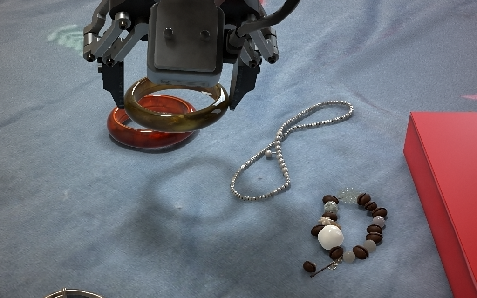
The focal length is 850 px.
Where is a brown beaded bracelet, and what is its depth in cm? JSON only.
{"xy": [332, 239], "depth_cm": 58.9}
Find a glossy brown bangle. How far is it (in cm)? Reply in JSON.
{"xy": [178, 123], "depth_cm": 59.0}
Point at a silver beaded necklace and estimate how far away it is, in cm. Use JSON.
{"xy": [282, 137], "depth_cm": 71.1}
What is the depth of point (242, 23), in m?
0.524
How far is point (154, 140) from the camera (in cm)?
69.1
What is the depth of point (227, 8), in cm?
52.0
